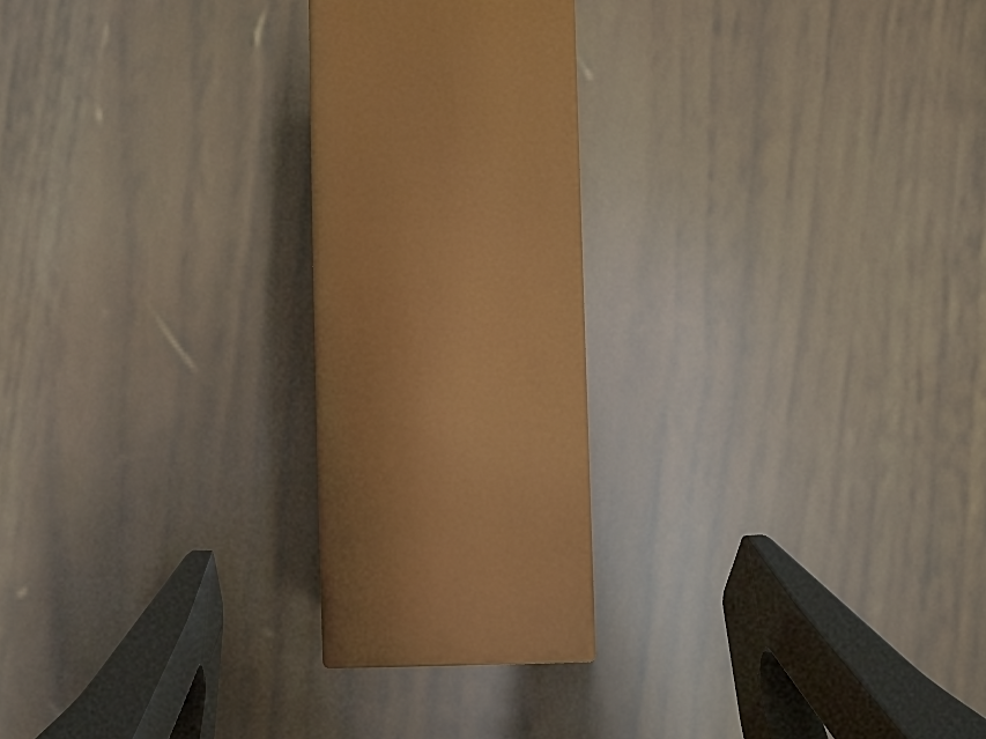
how far left-right is point (983, 622) relative to the hand
[millimeters] Answer in a sentence.
Answer:
The arm's lateral step to align the jaws with point (983, 622) is 103 mm right.
Do we move right or left to line up with point (155, 125)? Tell me briefly.
Answer:
To reach point (155, 125), the hand has to go left.
sideways move needed to align with the brown block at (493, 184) in millimeters? Answer in a sentence.
Answer:
Taken left-right from the claw, the brown block is located 3 mm right.
How far is point (781, 59) from the end of the gripper fingers in millimeters? Tell me briefly.
Answer:
Straight-line range from the fingertips to point (781, 59): 130 mm.
How far in the gripper's pointing direction does the brown block lie beyond the fingertips in millimeters? Answer in a sentence.
Answer:
The brown block lies ahead of the gripper tips, along the gripper axis, by 41 mm.
how far ahead along the gripper direction is point (155, 125)
[millimeters] Answer in a sentence.
Answer:
The approach depth from the fingertips to point (155, 125) is about 98 mm.
